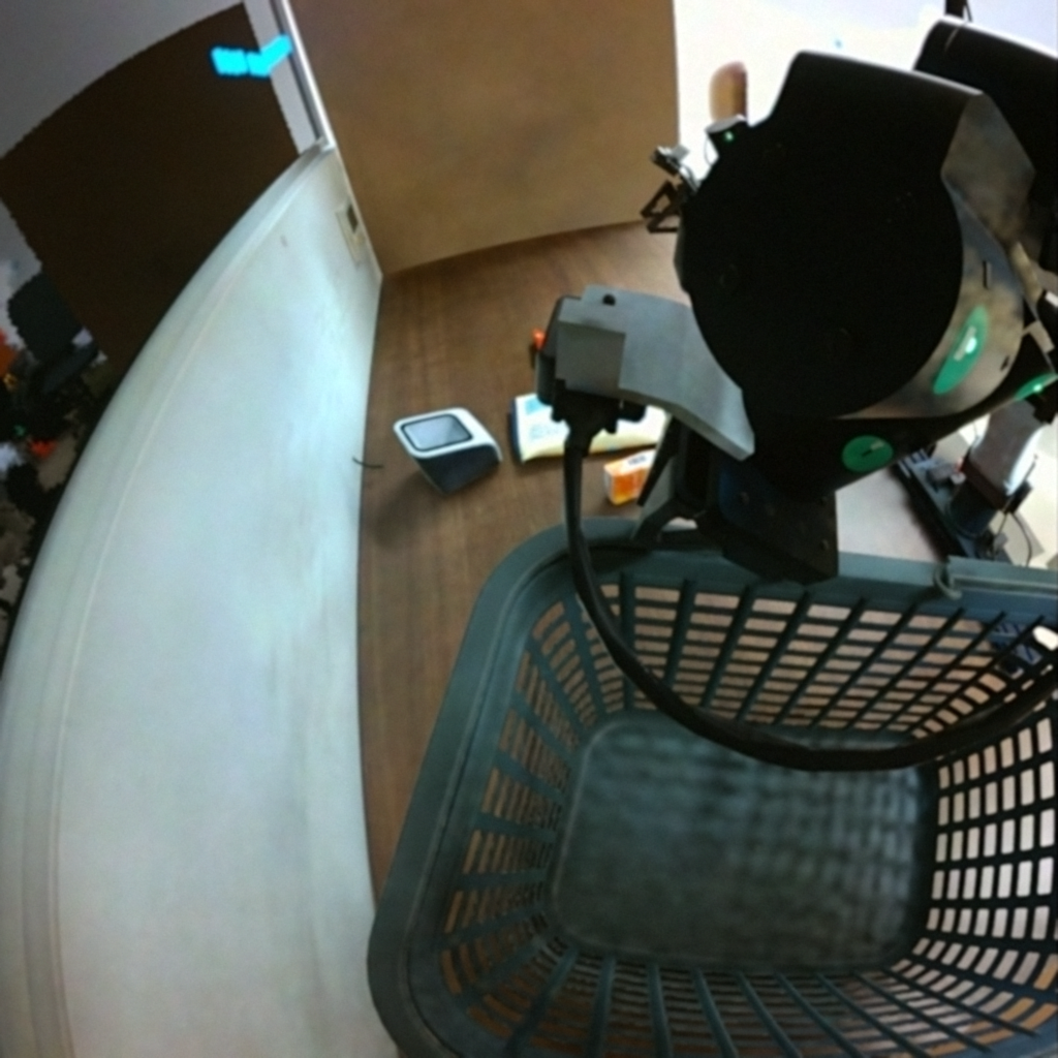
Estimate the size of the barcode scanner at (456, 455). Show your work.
Actual size ≈ 10.6 cm
Edges: (429, 414), (472, 479)
Size in the image = √((472 - 429)² + (479 - 414)²) = 78 px
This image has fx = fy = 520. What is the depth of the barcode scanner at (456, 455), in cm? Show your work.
Distance from the camera = focal length · actual size / size in the image = 520 · 10.6 / 78 = 70.7 cm
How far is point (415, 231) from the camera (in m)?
1.093
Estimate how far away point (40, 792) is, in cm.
14.5
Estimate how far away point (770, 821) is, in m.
0.376
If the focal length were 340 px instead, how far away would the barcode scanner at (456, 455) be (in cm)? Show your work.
Distance from the camera = focal length · actual size / size in the image = 340 · 10.6 / 78 = 46.2 cm
